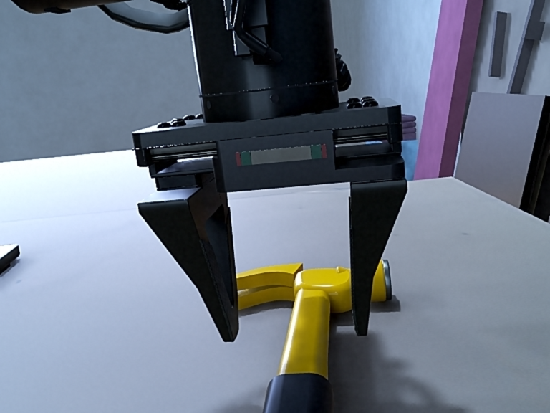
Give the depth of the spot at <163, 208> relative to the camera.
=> about 21.8 centimetres
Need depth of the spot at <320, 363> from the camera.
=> about 25.6 centimetres
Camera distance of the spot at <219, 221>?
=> about 27.0 centimetres
